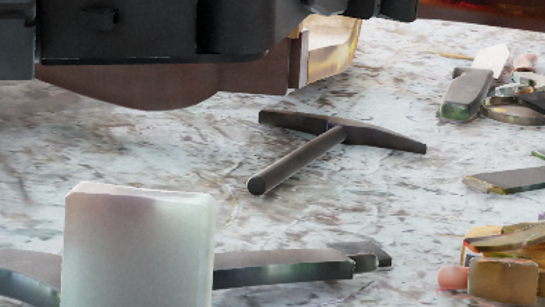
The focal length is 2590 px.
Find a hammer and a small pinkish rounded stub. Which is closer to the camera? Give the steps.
Hammer: at (360, 134), depth ≈ 213.8 cm
Small pinkish rounded stub: at (457, 277), depth ≈ 179.8 cm
Compare the depths: 179.8 < 213.8
Closer: small pinkish rounded stub
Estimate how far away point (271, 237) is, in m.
1.880
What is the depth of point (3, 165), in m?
1.986
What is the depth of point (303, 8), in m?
1.741
